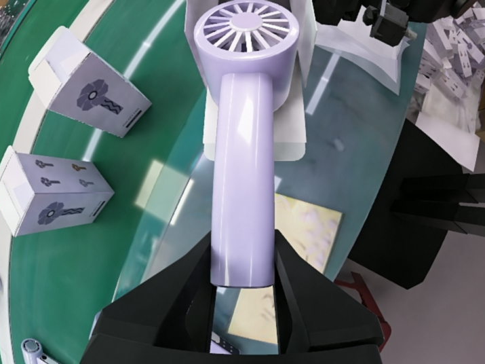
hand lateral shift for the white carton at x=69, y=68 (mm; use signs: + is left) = 177
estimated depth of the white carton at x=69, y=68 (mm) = 167
